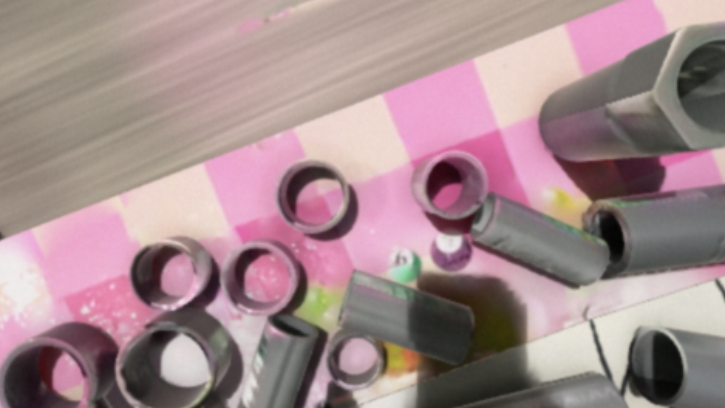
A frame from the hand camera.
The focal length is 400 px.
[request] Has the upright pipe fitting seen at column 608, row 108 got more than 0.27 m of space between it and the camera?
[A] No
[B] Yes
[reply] [A]
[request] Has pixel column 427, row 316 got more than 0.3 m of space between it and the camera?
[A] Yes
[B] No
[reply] [B]
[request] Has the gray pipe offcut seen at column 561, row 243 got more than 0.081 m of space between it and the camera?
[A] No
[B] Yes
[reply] [B]
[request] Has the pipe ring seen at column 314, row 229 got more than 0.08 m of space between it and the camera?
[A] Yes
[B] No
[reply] [A]
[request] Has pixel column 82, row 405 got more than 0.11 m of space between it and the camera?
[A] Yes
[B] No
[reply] [A]
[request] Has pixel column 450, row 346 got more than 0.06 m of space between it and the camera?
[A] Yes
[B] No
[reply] [A]
